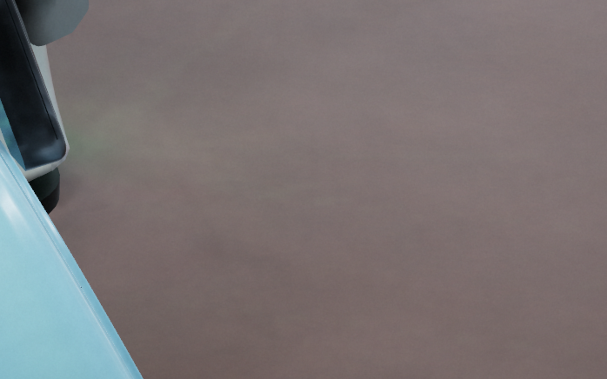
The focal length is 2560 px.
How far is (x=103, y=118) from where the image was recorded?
1279 millimetres

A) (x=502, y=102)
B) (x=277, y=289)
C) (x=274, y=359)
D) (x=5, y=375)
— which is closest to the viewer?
(x=5, y=375)

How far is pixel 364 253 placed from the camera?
3.657ft

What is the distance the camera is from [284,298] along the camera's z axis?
1.063 m

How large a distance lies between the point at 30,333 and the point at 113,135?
35.43 inches

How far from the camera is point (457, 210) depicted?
116.9 cm

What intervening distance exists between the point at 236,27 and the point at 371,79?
11.7 centimetres

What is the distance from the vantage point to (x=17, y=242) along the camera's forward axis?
36.3 centimetres

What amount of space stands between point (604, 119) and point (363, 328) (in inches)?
12.19

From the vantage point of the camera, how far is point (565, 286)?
108.5 centimetres

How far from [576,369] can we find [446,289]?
0.094 metres

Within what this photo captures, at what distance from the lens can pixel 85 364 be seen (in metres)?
0.360

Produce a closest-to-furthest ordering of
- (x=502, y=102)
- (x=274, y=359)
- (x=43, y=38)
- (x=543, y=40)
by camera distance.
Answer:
(x=43, y=38) → (x=274, y=359) → (x=502, y=102) → (x=543, y=40)

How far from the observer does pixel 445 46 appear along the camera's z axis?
1416 millimetres

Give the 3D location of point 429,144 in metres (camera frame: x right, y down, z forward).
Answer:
(0.062, -0.022, 1.256)

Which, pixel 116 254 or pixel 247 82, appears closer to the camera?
pixel 116 254

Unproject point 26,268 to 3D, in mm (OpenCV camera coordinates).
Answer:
(-39, 11, 362)

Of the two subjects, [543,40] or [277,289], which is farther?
[543,40]

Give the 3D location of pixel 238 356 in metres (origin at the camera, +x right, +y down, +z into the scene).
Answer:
(-0.025, 0.066, 1.005)

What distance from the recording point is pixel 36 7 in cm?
39.9

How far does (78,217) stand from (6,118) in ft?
2.474

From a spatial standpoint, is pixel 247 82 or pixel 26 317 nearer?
pixel 26 317

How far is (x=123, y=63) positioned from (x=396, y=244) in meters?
0.294
